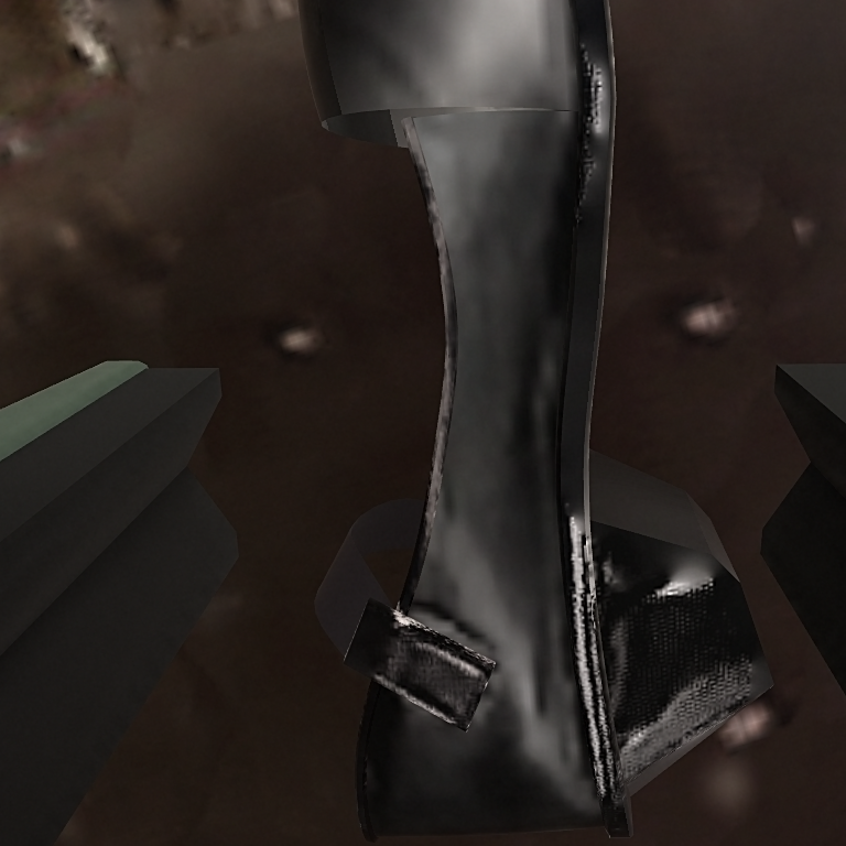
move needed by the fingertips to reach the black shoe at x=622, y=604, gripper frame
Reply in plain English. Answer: Roughly 2.1 centimetres right, 4.5 centimetres down and 4.6 centimetres forward.
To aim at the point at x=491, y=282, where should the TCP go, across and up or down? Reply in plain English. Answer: Move 0.2 centimetres left and 1.2 centimetres up.
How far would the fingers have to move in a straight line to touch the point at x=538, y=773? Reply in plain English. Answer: Around 8.8 centimetres to the point at x=538, y=773.
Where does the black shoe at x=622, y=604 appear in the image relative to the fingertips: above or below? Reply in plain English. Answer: In the image, the black shoe at x=622, y=604 is below the fingertips.
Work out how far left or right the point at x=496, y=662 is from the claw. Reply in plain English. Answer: Approximately 0.1 centimetres left.
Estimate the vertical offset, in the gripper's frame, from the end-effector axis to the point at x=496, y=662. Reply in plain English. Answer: Move 5.3 centimetres down.
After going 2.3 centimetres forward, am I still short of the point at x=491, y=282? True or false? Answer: true
